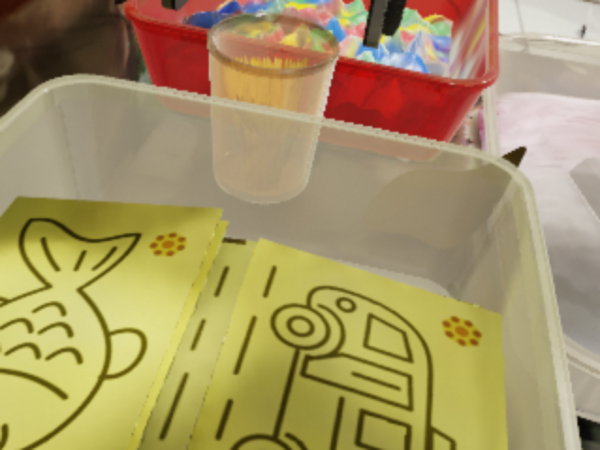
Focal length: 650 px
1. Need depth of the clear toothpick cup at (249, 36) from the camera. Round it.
approximately 12 inches
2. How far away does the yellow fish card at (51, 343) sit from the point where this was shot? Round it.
approximately 7 inches
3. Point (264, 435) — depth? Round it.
approximately 7 inches
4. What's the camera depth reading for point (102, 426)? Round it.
approximately 6 inches
